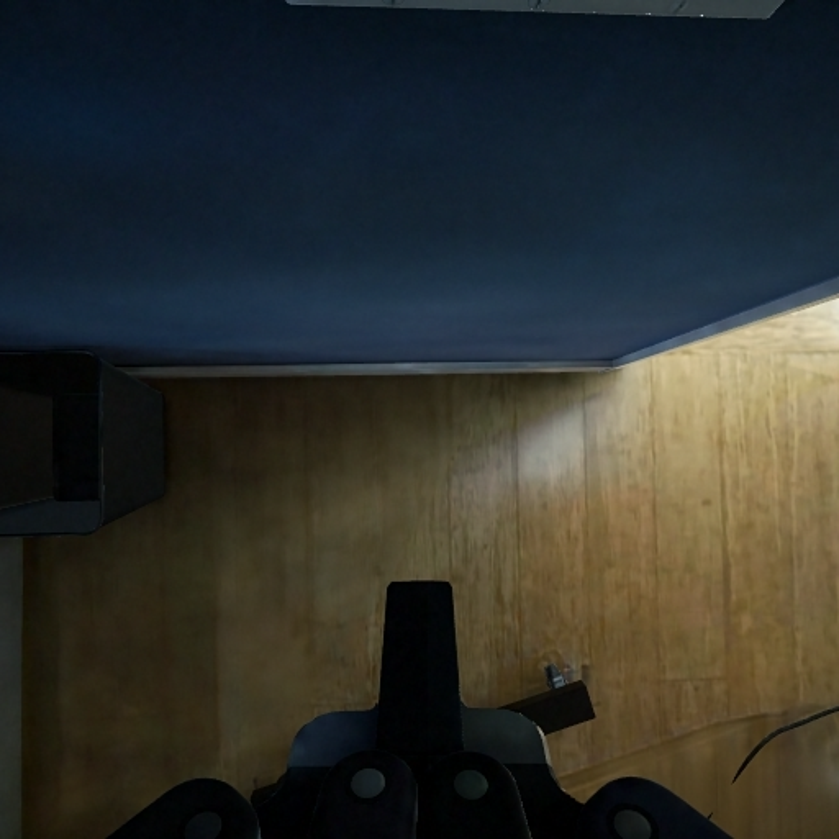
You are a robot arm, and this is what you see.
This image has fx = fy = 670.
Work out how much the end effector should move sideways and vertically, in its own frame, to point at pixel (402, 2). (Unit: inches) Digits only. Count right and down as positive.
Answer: [-0.2, -4.9]
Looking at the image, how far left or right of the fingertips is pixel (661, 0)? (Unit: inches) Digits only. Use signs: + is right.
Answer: 3.0
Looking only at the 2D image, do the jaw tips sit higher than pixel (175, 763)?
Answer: yes
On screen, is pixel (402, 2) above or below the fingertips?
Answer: above
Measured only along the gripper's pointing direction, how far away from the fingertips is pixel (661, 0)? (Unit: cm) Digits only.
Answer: 14.6
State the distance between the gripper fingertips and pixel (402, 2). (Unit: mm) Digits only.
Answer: 191
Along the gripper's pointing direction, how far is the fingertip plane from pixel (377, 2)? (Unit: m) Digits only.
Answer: 0.145
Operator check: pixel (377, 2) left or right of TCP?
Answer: left
